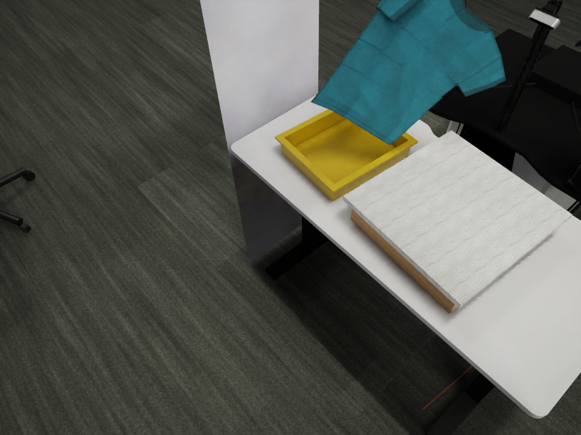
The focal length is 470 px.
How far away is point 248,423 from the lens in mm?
1772

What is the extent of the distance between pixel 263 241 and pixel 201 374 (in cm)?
63.6

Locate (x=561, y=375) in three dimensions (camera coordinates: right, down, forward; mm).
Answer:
(646, 377, 1116)

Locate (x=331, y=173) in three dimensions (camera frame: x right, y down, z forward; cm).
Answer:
(13.4, -14.3, 152.2)

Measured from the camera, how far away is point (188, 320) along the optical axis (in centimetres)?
203.5

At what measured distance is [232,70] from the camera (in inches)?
56.25

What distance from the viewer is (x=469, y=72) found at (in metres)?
1.196

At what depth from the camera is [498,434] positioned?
1.731 metres

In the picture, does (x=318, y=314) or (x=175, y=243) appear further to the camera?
(x=175, y=243)

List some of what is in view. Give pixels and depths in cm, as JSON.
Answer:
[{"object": "board", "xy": [475, 222], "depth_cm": 126.5}]

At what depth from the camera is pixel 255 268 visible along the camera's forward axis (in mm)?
2187

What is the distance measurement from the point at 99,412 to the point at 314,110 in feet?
4.651

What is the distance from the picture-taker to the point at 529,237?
1231 millimetres

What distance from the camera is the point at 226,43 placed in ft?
4.442

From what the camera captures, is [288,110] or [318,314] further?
[318,314]

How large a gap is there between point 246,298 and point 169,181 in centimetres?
84.4

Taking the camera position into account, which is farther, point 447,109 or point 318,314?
point 318,314

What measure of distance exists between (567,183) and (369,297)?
938 mm
